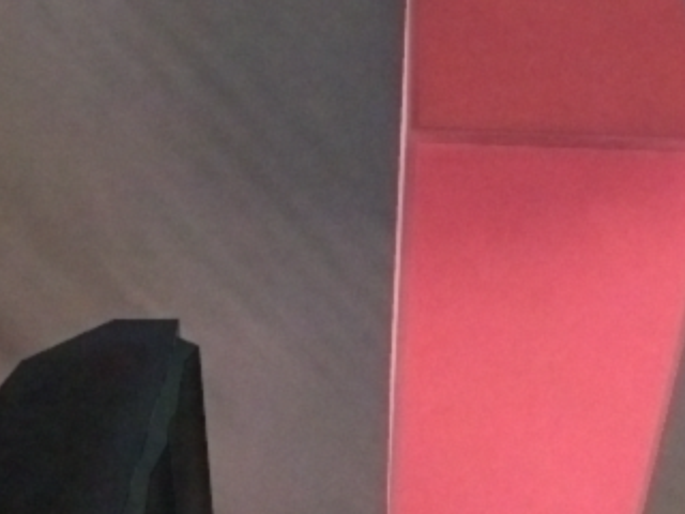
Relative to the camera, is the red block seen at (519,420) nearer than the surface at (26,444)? No.
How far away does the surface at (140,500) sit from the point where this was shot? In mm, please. 90 mm.
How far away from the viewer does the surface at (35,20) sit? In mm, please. 188 mm.
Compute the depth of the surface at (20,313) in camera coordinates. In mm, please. 224 mm.
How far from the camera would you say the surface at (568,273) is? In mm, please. 138 mm.
